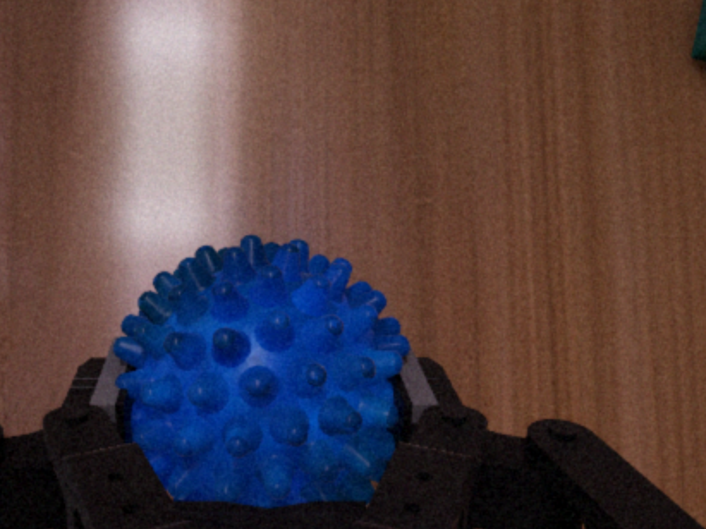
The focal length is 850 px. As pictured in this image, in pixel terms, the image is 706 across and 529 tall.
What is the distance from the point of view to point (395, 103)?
342mm

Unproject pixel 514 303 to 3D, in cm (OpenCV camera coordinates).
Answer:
(6.1, 1.5, 33.7)

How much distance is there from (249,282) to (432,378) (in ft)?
0.152

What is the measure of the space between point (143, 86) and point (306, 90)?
0.064m

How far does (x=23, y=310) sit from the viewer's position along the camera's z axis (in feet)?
1.020

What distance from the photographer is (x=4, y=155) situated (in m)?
0.318

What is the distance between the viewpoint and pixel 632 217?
1.141ft

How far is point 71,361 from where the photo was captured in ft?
1.019

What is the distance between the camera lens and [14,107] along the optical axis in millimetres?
322

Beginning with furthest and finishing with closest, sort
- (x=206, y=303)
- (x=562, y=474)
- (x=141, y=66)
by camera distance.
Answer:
1. (x=141, y=66)
2. (x=206, y=303)
3. (x=562, y=474)

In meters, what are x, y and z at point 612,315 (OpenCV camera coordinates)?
(0.098, 0.020, 0.341)

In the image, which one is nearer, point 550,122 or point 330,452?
point 330,452

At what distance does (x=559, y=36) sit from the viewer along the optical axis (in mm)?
355

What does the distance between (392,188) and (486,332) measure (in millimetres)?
66

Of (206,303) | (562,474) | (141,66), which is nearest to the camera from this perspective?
(562,474)

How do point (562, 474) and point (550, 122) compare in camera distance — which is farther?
point (550, 122)

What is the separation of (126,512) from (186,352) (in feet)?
0.150

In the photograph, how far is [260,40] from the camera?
0.338 meters

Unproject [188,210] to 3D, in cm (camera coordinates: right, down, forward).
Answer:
(-6.3, -2.1, 32.5)

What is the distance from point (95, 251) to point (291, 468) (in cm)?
18.3

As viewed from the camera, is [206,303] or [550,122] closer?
[206,303]

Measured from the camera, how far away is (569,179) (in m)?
0.347
